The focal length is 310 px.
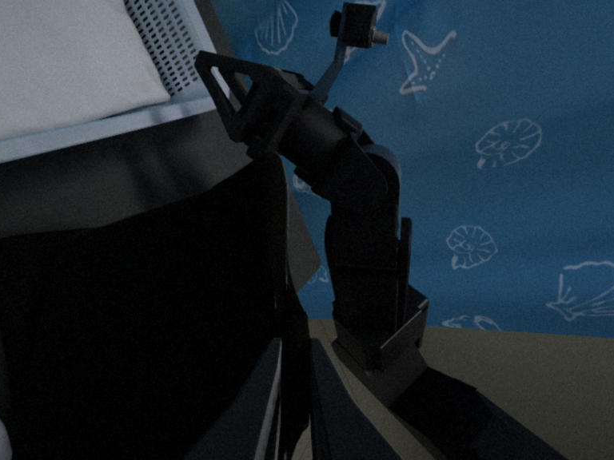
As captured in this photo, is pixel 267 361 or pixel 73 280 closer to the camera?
pixel 267 361

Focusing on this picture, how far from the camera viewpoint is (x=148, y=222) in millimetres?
206

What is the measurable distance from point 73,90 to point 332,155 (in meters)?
0.32

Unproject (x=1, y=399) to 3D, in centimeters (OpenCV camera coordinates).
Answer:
(-29.4, 16.3, 29.4)

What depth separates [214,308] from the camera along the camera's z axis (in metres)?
0.14

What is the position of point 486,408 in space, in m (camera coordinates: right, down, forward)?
(0.200, 0.200, 0.358)

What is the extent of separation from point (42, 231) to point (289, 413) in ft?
1.20

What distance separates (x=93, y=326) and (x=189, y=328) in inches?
4.11

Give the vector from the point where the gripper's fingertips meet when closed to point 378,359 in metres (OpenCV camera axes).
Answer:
(0.092, 0.121, 0.289)

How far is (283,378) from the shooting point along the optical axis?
9.5 centimetres

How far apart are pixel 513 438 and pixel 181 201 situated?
0.39 m

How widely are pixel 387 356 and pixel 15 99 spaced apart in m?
0.50

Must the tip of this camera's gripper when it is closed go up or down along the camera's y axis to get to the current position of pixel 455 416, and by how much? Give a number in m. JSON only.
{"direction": "down", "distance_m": 0.176}

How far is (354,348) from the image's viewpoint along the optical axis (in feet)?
1.33

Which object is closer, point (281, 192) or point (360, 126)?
point (281, 192)

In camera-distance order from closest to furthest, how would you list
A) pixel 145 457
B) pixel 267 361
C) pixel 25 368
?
1. pixel 267 361
2. pixel 145 457
3. pixel 25 368

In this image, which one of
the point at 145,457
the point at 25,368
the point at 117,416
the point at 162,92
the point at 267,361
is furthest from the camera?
the point at 162,92

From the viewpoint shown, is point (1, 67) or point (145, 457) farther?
point (1, 67)

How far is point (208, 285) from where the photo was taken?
150 millimetres

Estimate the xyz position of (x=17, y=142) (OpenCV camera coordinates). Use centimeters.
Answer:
(-23.5, -7.1, 24.9)

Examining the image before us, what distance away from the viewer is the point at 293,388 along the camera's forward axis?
3.67 inches

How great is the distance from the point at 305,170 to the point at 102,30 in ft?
1.12

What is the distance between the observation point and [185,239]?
178 mm

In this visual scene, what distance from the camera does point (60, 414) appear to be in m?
0.21

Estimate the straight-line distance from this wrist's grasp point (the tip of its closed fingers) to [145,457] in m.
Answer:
0.12

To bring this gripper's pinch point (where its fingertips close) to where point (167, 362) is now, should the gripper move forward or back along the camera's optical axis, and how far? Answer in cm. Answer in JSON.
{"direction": "forward", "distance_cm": 5.7}

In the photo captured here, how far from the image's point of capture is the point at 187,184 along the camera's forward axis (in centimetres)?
48.0
